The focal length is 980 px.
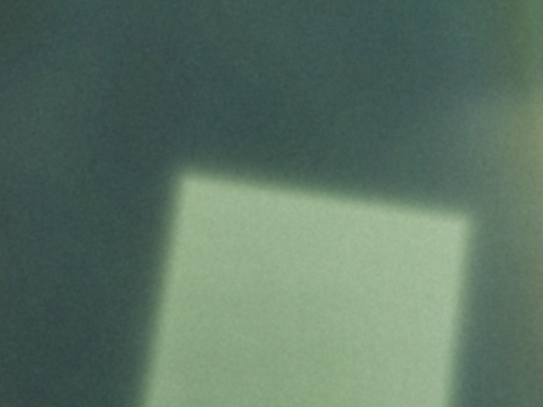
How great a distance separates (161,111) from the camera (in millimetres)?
115

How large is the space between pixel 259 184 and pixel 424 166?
0.019 m

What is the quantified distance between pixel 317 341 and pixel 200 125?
0.028 m

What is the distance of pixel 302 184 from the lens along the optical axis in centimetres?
11.4

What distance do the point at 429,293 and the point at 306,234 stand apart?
0.015m

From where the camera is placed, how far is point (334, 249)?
0.113m

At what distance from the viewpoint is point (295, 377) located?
0.111 metres

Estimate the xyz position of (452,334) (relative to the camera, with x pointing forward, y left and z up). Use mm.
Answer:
(112, -20, -15)

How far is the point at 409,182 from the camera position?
0.114 metres

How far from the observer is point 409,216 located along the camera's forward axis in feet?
0.374

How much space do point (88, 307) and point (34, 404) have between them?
0.040 feet

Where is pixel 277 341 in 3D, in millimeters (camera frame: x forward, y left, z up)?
(112, -1, -16)

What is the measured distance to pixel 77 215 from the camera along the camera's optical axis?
0.372ft

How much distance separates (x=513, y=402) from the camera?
11.1 centimetres

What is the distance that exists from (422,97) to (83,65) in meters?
0.041

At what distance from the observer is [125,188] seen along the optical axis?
4.49 inches

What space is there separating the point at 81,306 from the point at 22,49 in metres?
0.032

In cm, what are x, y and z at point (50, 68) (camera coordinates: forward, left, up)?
(11.6, 2.7, 1.6)
